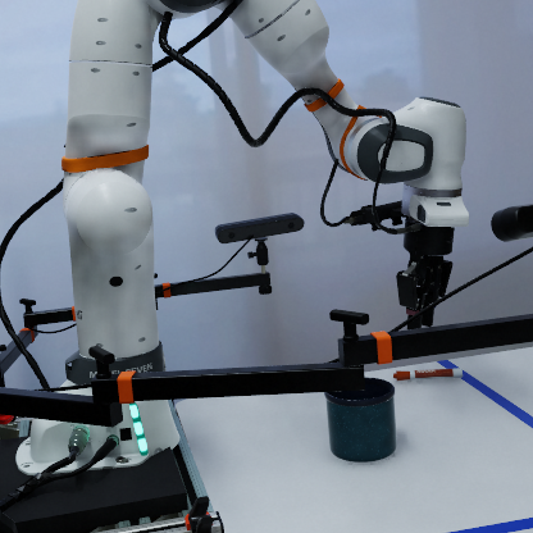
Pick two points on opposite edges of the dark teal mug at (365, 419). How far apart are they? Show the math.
Physical size ≈ 9.5 cm
Edges: (328, 421), (395, 418)
Size in pixels = √((395 − 328)² + (421 − 418)²) = 67 px
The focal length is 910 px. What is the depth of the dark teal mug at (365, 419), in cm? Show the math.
Depth = focal length × physical size ÷ size in pixels = 910 × 9.5 ÷ 67 = 129.0 cm
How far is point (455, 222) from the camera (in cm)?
130.3
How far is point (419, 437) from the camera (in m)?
1.34
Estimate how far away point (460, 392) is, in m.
1.51
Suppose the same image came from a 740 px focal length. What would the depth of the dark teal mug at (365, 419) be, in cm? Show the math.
Depth = focal length × physical size ÷ size in pixels = 740 × 9.5 ÷ 67 = 104.9 cm
